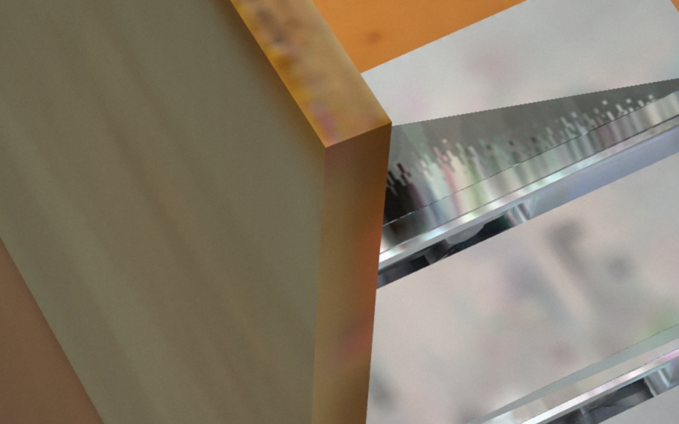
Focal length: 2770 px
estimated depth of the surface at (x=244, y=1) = 0.30 metres
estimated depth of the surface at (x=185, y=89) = 0.33 metres
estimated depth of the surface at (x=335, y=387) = 0.33 metres
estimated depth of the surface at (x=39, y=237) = 0.44 metres
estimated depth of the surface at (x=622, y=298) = 0.52 metres
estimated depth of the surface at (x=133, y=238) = 0.38 metres
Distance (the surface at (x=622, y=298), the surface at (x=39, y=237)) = 0.13 metres
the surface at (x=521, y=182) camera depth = 0.53 metres
